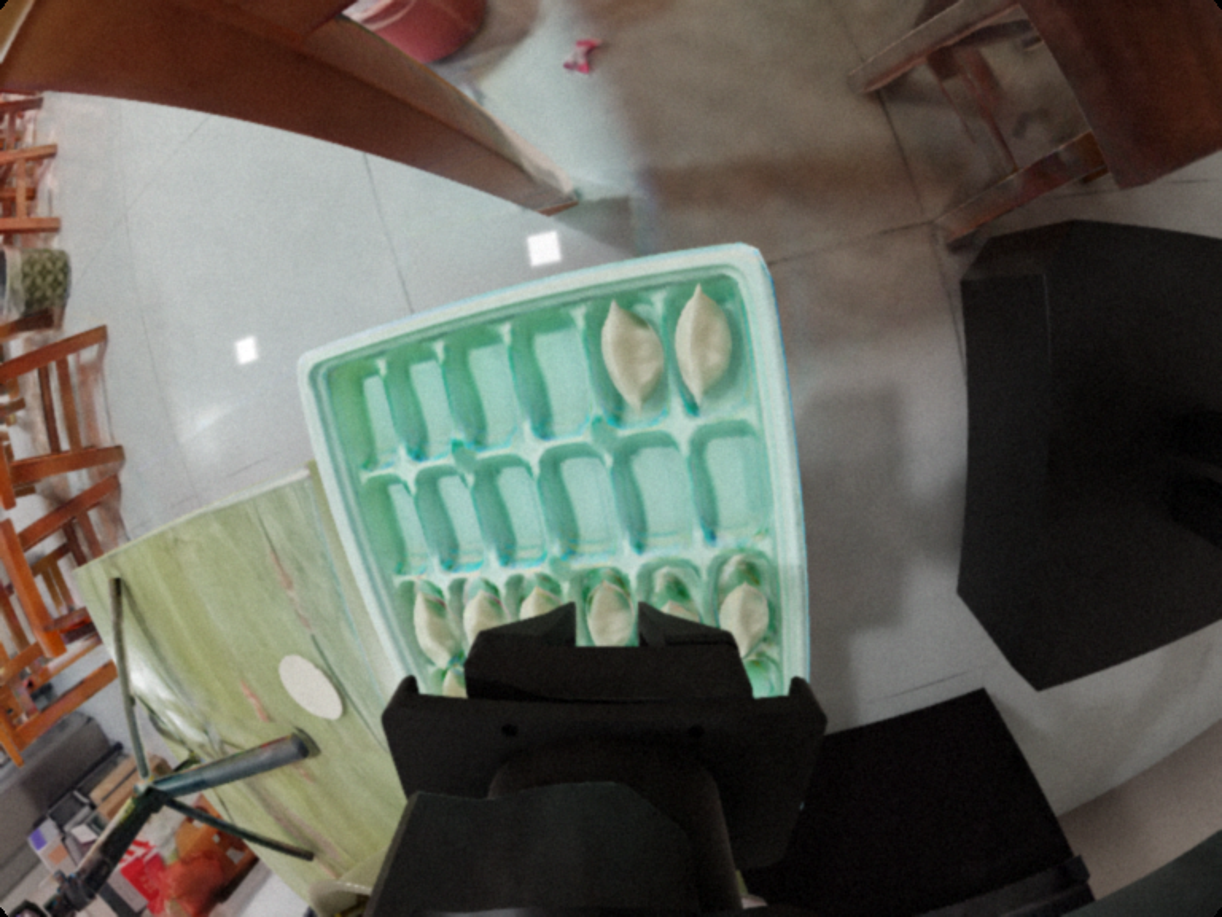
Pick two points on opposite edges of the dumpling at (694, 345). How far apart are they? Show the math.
Real size ≈ 2.3 cm
Endpoints: (676, 349), (730, 340)
Size in the image = sqrt((730 - 676)^2 + (349 - 340)^2) = 55 px
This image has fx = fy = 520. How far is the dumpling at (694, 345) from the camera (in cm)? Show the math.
Distance from the camera = focal length * real size / size in the image = 520 * 2.3 / 55 = 21.7 cm
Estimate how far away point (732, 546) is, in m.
0.243
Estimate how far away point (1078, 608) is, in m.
0.463
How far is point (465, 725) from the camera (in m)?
0.101
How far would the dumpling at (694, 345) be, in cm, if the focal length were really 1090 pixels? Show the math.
Distance from the camera = focal length * real size / size in the image = 1090 * 2.3 / 55 = 45.6 cm
